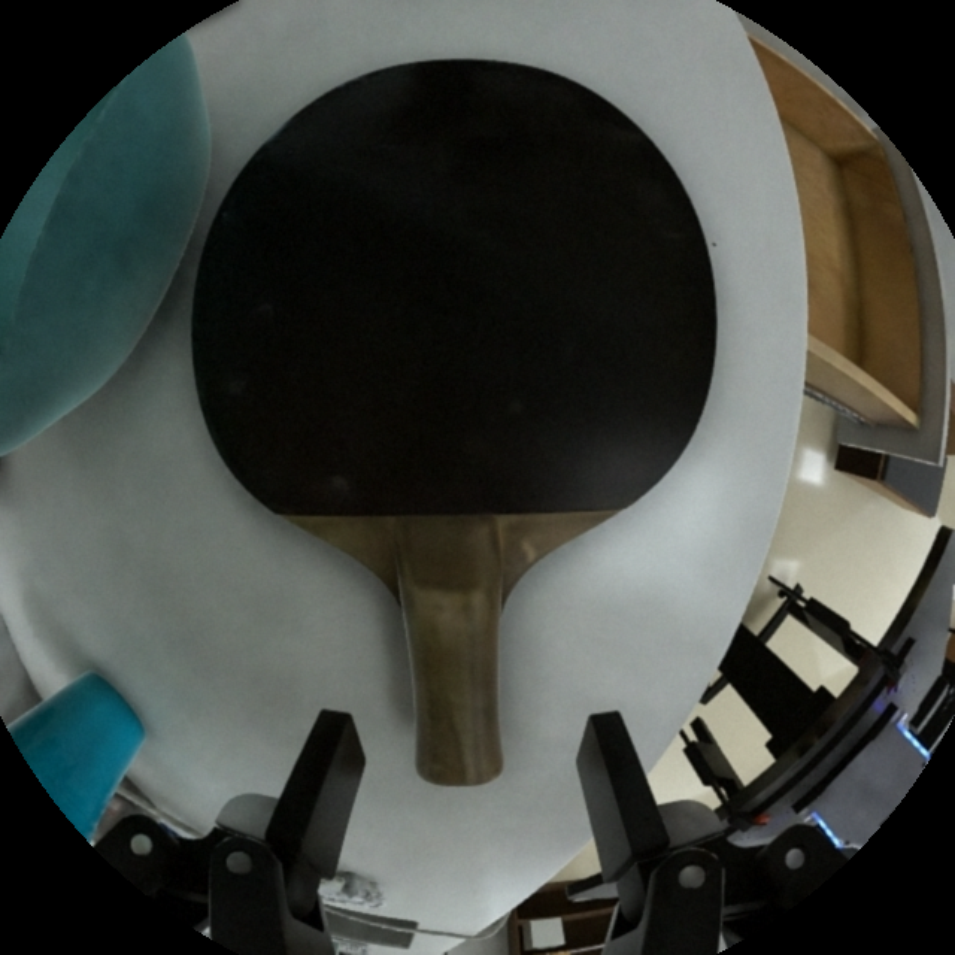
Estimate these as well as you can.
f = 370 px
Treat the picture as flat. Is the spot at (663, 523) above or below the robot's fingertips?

The spot at (663, 523) appears above the robot's fingertips in the picture.

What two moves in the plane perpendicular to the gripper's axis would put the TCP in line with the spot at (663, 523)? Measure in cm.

Move 6.0 cm to the right and 4.1 cm up.

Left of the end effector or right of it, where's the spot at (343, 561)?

I'd say left.

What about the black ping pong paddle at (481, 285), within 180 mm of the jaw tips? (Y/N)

Y.

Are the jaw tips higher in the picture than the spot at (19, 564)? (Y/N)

N.

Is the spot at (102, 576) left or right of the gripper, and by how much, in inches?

I'd say 7.3 in to the left.

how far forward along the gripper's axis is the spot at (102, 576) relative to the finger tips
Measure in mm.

Approx. 37 mm.

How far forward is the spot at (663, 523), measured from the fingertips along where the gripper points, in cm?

4.0 cm from the fingertips.

